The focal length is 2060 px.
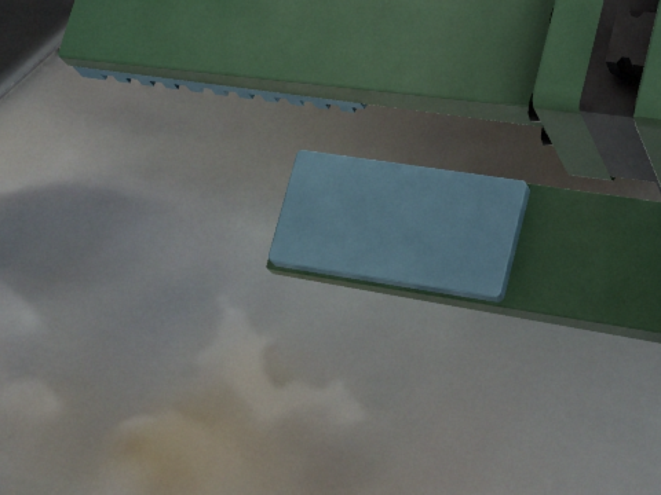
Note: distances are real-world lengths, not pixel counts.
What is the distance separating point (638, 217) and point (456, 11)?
0.326 feet

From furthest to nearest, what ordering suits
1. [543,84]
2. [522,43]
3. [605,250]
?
[605,250], [522,43], [543,84]

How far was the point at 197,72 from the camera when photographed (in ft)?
0.962

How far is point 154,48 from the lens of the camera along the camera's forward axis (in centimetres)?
29.7

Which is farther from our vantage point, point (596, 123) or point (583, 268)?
point (583, 268)

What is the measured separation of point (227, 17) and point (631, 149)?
0.218 feet

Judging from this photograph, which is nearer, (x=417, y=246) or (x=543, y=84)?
(x=543, y=84)

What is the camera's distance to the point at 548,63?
0.253 metres

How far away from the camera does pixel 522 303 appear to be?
0.370 metres

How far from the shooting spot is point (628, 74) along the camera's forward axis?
25.1cm

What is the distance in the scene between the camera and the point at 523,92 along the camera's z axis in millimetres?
274

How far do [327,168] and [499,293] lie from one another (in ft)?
0.140

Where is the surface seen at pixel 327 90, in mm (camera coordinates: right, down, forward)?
(0, -22, 287)

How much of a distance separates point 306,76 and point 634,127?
5.4 cm

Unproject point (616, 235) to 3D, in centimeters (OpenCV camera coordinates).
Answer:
(5.1, -0.2, 36.9)

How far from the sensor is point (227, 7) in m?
0.295

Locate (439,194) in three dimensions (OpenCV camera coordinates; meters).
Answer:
(0.020, -0.010, 0.379)

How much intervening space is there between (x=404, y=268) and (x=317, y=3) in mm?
96

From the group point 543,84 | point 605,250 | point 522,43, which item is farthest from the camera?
point 605,250

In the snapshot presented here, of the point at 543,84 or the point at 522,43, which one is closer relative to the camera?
the point at 543,84

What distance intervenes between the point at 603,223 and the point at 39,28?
0.775ft

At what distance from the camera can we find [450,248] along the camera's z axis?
375 mm

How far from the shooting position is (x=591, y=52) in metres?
0.252
